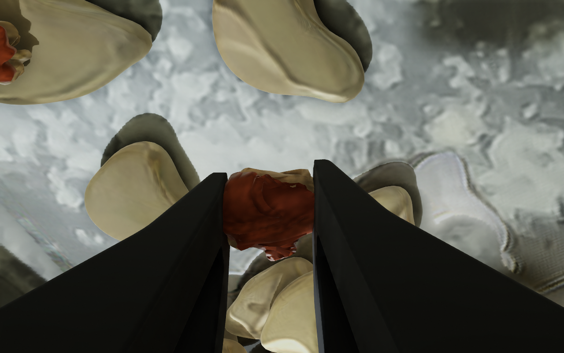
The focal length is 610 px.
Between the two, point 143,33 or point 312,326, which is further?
point 312,326

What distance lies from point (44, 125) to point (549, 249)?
0.631ft

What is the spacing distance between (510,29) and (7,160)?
173mm

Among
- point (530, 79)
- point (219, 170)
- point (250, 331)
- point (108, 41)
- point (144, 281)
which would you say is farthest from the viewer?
point (250, 331)

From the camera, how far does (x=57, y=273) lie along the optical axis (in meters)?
0.243

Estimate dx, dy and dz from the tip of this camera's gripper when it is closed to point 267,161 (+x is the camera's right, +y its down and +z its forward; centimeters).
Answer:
(-0.3, -0.9, 9.7)

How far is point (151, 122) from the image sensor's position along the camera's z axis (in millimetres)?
204

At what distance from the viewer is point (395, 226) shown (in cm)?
7.2

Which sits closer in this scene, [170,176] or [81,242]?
[170,176]

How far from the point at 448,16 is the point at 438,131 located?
0.040 m

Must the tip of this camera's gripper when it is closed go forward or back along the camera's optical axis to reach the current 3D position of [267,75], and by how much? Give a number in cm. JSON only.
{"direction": "forward", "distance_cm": 6.2}

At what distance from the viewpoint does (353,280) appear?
0.209 ft

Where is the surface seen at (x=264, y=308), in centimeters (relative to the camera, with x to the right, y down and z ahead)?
(-0.7, 5.1, 23.3)

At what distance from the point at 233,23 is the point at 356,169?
0.241 feet

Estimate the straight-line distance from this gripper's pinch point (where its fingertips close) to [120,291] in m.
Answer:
0.057

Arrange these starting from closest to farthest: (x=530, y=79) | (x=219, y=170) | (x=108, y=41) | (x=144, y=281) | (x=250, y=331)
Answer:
(x=144, y=281) → (x=108, y=41) → (x=530, y=79) → (x=219, y=170) → (x=250, y=331)

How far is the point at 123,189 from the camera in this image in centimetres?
20.1

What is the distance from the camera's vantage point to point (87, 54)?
0.578 ft

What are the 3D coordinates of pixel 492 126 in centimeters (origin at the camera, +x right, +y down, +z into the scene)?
(7.1, -1.7, 20.4)

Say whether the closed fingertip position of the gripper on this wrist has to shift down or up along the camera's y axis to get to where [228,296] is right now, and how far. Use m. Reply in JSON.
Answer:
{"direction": "down", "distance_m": 0.046}

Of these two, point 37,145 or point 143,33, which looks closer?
point 143,33

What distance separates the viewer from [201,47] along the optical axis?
18.8 cm

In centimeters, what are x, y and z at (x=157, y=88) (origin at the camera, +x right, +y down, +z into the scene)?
(-4.0, -2.9, 19.6)

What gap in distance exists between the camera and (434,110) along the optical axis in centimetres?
20.1

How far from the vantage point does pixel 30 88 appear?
181 millimetres

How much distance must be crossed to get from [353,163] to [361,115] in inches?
0.74

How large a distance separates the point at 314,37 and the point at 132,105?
6.7 centimetres
